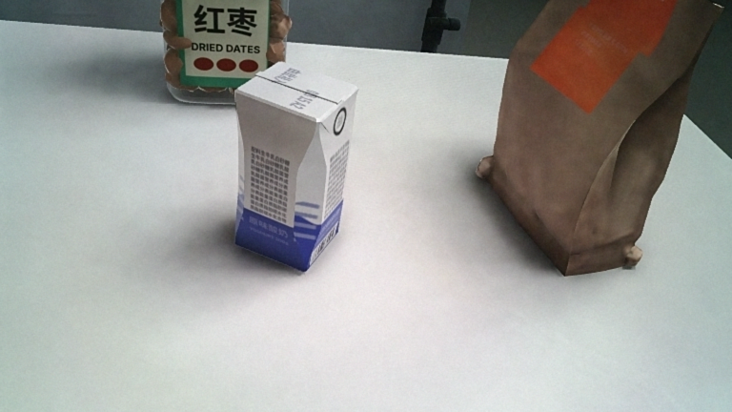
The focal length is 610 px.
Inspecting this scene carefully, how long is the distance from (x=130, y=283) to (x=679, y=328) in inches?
11.78

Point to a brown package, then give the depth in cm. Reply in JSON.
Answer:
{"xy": [570, 120], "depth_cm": 34.3}

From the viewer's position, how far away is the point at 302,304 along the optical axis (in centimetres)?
31.8

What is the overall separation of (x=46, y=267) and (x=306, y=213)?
138mm

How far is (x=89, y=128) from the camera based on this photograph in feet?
1.38

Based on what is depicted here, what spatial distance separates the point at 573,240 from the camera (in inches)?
13.74

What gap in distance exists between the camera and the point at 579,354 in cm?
31.6

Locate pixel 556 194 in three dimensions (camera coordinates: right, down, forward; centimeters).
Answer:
(11.1, -0.7, 35.7)

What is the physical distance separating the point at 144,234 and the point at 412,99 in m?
0.26

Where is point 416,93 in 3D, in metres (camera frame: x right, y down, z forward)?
(0.044, -0.097, 0.529)

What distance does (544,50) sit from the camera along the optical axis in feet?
1.22

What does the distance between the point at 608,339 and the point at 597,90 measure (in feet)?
0.44

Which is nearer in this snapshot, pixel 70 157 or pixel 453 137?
pixel 70 157

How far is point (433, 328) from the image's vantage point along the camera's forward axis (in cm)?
31.7

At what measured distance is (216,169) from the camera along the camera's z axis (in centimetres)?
40.3

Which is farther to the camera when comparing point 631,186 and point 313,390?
point 631,186

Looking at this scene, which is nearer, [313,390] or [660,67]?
[313,390]

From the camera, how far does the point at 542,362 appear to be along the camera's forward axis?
1.011 ft
